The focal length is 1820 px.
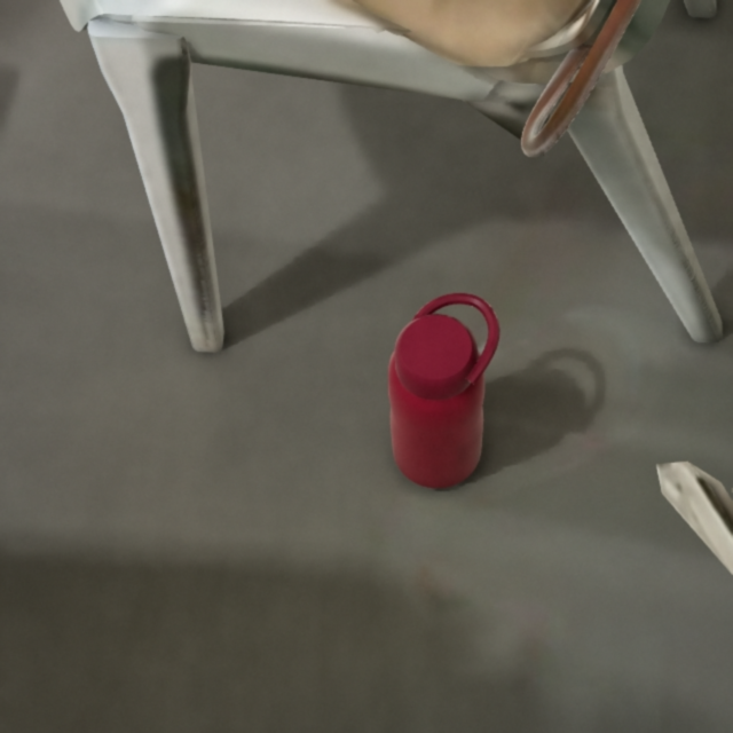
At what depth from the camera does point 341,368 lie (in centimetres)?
141.5

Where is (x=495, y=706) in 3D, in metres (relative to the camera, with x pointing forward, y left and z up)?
(1.295, -0.091, -0.241)

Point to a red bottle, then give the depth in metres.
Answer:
(426,439), 1.281 metres

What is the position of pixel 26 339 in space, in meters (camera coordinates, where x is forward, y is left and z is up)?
(1.437, 0.267, 0.021)

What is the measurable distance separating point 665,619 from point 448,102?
472 mm

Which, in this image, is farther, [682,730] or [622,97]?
[682,730]

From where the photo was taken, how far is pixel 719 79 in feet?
4.97

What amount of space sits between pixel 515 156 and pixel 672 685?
1.489 ft

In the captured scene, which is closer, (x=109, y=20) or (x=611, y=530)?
(x=109, y=20)

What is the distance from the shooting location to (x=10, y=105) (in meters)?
1.53

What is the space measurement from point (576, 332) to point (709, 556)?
0.20 metres

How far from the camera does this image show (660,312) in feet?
4.68

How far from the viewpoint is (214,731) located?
1.29m

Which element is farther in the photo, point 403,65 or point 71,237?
point 71,237

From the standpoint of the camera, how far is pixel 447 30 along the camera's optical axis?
1.02m

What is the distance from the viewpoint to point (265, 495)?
1372 millimetres

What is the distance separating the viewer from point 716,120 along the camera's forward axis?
1499 millimetres

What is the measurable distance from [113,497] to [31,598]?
0.317 feet
